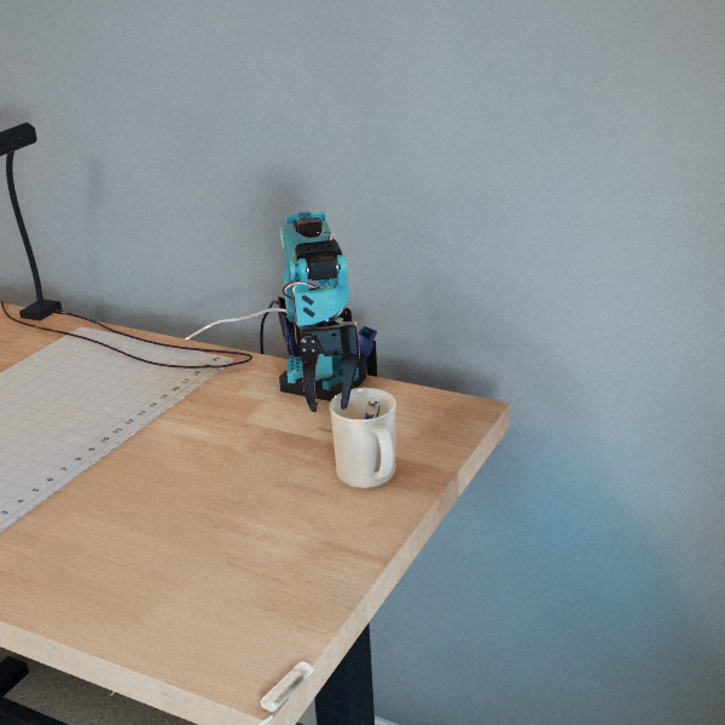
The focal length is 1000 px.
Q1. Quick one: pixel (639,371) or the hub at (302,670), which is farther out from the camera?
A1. pixel (639,371)

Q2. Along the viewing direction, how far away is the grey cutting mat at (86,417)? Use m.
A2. 1.38 m

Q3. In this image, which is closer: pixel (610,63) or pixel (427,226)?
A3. pixel (610,63)

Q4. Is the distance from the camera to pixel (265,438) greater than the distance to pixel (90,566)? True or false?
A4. true

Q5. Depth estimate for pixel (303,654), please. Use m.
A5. 0.96 m

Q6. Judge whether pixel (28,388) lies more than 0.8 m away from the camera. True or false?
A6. true

